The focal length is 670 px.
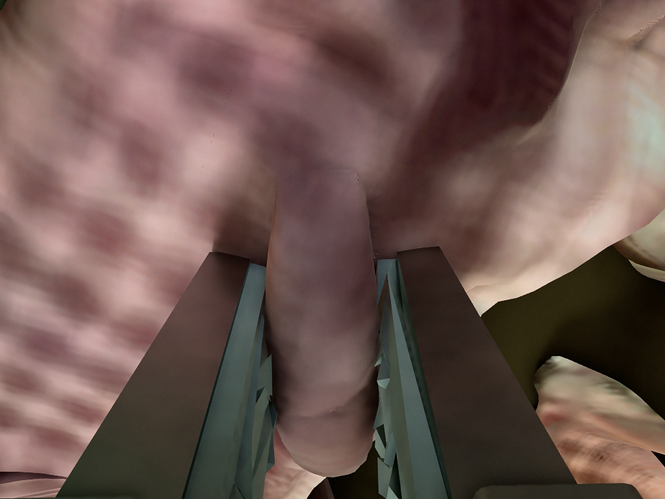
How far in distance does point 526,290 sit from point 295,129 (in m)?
0.035

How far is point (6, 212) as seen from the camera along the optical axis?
0.247ft

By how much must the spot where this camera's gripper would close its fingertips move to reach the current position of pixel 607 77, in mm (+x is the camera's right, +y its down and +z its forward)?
(31, -27, 4)

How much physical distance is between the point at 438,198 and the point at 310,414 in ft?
0.078

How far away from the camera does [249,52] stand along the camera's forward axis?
63mm

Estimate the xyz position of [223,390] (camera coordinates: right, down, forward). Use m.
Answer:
(-0.008, 0.010, 0.046)

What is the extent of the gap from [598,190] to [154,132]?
4.5 centimetres

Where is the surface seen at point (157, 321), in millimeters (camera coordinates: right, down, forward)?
(-21, 9, 80)

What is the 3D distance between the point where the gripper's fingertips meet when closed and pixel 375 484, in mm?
194

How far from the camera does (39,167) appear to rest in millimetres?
71

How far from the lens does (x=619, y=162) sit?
0.072 metres

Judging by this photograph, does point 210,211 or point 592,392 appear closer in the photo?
point 210,211

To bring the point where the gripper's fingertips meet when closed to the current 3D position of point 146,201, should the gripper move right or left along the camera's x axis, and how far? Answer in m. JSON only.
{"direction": "left", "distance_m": 0.018}

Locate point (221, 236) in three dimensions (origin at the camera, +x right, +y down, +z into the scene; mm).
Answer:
(-11, -1, 67)

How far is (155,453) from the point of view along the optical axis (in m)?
0.040

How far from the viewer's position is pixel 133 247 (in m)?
0.073

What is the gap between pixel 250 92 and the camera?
0.203 ft

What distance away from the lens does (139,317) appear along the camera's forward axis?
80 mm

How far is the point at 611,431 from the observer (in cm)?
20.9

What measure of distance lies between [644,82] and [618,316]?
6.10 inches

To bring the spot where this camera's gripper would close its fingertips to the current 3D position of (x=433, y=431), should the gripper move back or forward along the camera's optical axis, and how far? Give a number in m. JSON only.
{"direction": "back", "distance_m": 0.027}

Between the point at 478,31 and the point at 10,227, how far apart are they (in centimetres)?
5.4

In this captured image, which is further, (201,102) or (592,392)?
(592,392)
